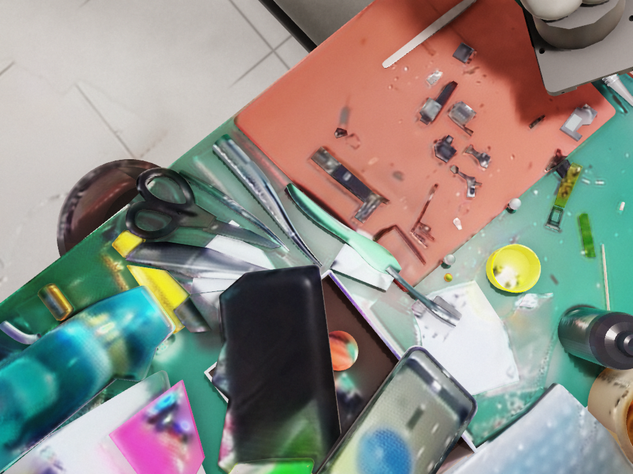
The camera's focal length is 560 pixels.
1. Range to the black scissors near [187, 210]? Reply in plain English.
514 mm.
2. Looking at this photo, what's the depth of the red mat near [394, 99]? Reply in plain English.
510 mm.
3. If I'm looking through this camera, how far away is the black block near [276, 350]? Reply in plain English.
456 mm from the camera.
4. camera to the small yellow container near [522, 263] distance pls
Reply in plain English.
Somewhere near 492 mm.
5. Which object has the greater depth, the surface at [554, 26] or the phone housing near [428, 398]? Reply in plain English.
Farther: the phone housing near [428, 398]
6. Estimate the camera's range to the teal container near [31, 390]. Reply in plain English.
509 mm or so.
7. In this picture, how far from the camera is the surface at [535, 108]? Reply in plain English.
Close to 499 mm.
